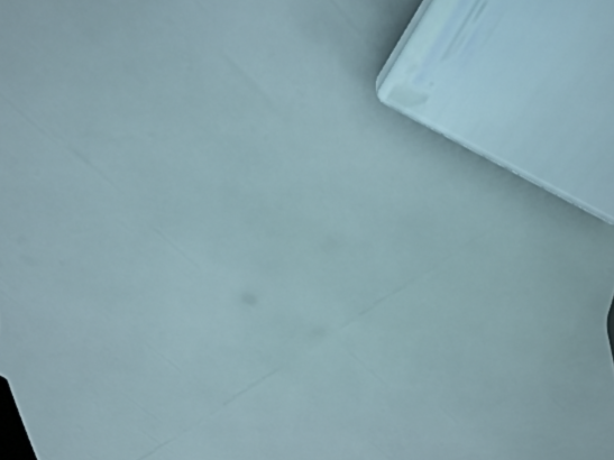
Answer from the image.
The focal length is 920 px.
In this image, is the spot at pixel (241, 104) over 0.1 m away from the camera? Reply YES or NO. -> YES.
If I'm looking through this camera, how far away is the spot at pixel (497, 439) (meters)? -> 0.259 m.
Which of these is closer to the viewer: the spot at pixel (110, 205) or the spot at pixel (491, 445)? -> The spot at pixel (110, 205).
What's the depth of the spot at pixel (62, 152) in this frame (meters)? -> 0.214 m.
